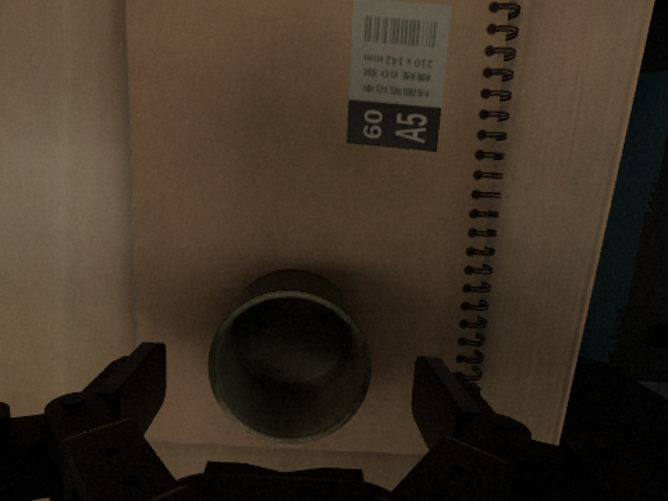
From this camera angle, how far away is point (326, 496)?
7.6cm

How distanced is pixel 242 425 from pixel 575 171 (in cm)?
17.4

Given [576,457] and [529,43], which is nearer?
[576,457]

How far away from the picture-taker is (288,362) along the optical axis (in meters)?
0.181

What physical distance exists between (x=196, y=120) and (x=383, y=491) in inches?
5.79

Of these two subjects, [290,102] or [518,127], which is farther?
[518,127]

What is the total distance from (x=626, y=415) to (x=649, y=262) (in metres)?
0.465

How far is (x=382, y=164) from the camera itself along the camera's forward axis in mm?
176

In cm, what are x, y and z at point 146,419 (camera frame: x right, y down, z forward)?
(-5.7, 5.1, 12.3)

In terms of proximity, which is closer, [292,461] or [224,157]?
[224,157]

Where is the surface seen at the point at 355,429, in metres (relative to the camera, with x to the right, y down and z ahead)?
(0.009, 0.081, 0.195)

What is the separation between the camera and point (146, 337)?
0.593ft

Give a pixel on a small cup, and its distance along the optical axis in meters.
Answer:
[292, 340], 0.179 meters

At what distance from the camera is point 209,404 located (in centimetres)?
18.8

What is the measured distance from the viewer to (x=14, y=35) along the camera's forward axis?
16.8 cm

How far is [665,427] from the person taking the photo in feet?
1.415

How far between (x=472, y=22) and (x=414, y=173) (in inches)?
2.39

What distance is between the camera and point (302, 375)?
18.2cm
